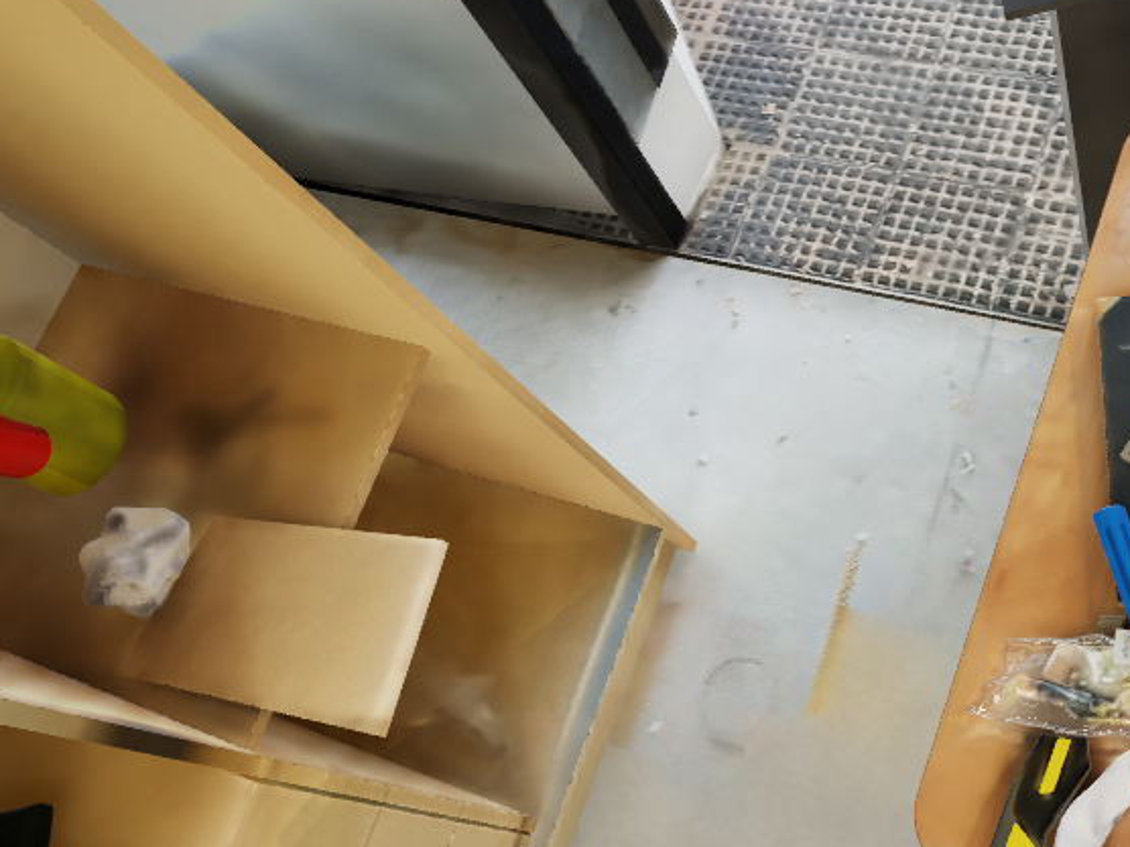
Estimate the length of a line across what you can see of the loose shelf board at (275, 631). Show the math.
Actual size: about 17.0 cm
Edges: (258, 706), (301, 526)
Size in pixels = sqrt((301 - 258)^2 + (706 - 526)^2) = 185 px
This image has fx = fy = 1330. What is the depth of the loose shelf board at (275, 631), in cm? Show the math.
Depth = focal length * actual size / size in pixels = 1330 * 17.0 / 185 = 122.2 cm
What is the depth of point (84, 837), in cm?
121.9
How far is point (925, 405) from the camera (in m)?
1.930
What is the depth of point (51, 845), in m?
1.226
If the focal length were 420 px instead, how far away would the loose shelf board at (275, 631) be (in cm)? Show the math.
Depth = focal length * actual size / size in pixels = 420 * 17.0 / 185 = 38.6 cm
